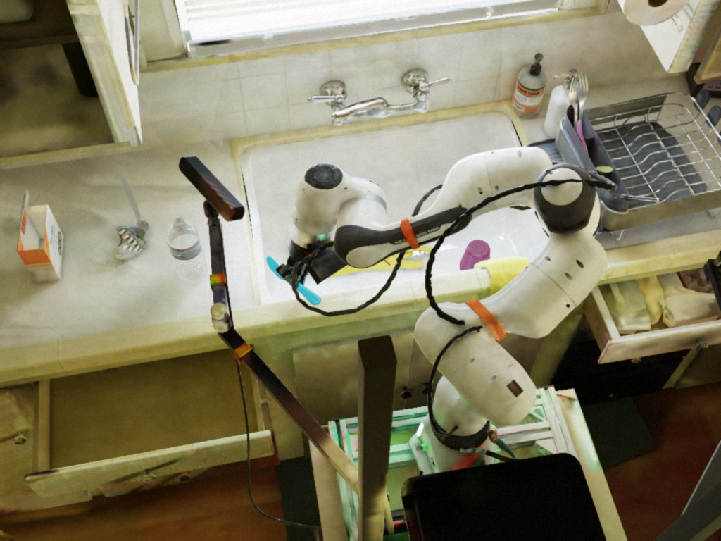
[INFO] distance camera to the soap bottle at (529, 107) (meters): 2.14
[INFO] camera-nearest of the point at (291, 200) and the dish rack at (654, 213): dish rack at (654, 213)
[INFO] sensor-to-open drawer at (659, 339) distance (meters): 1.94
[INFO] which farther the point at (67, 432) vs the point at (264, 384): point at (67, 432)
